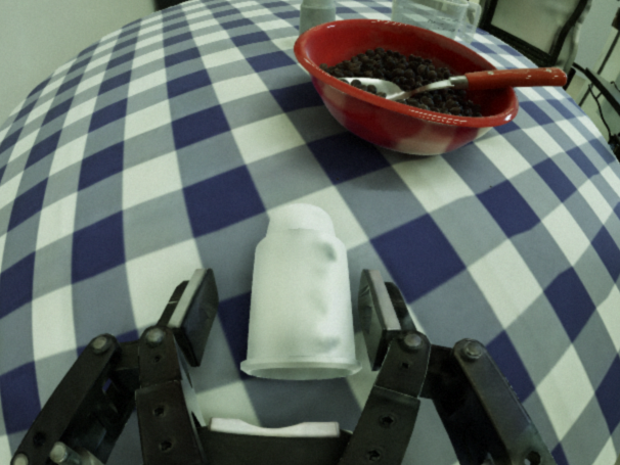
- The red-handled spoon at (492, 77) — depth in inches?
- 6.3 in.
- What's the distance from my viewpoint to the red bowl at (393, 119) in inches?
- 5.6 in.
- So which is further, pixel (529, 74) or pixel (331, 381)?
- Pixel (529, 74).
- Which one's further back, pixel (79, 282) or pixel (152, 118)?
- Pixel (152, 118).
- What's the z-distance of pixel (35, 347) from the camera in inches?
- 4.4 in.
- What's the range from the camera to pixel (389, 156) in inches?
- 7.5 in.
